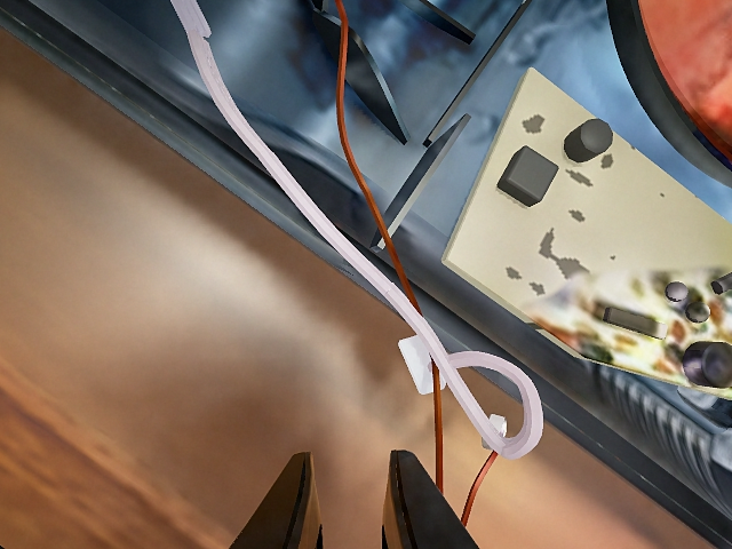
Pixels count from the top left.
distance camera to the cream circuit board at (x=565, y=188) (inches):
6.1
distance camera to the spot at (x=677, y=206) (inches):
6.3
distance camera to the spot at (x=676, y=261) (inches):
6.3
